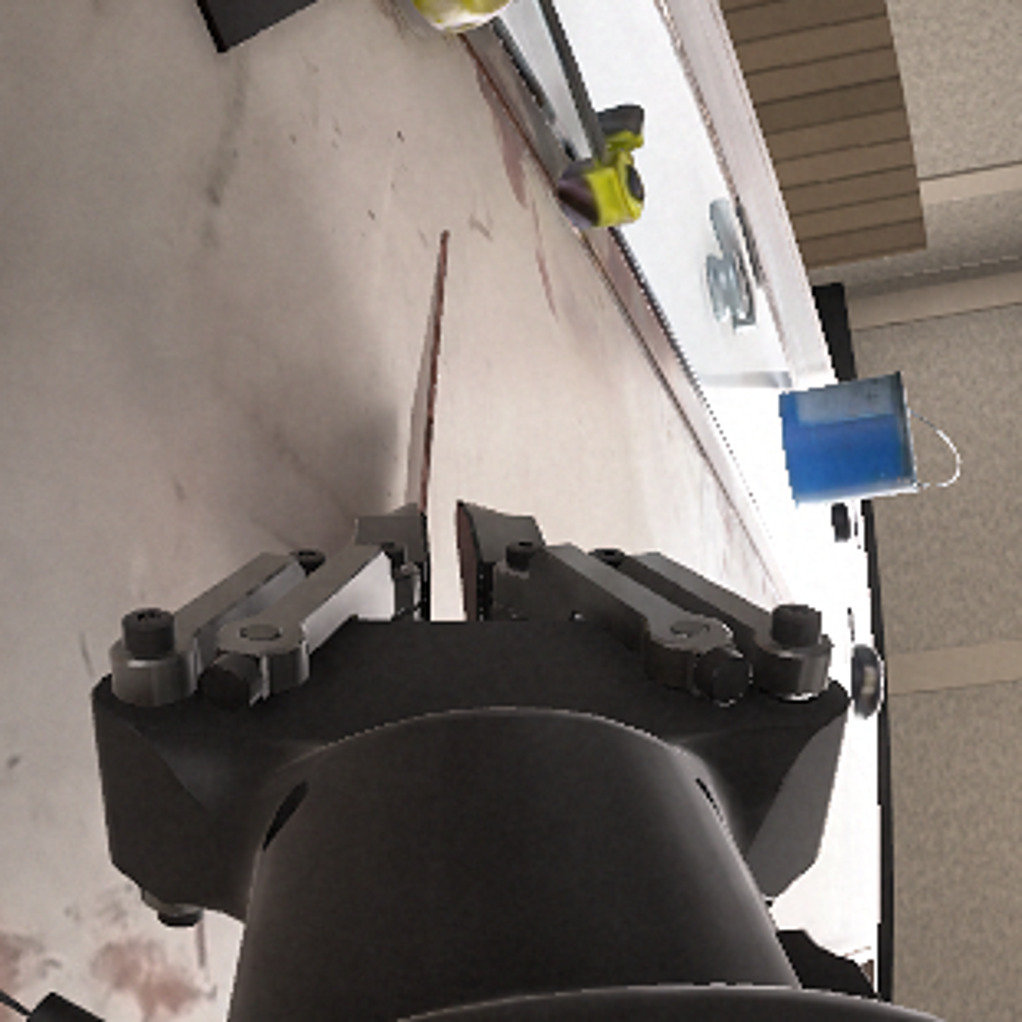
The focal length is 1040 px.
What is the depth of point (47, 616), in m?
0.189
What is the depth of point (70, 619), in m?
0.194
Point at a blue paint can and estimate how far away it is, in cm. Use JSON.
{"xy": [856, 451], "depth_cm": 123.0}
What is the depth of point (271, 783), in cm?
9.8
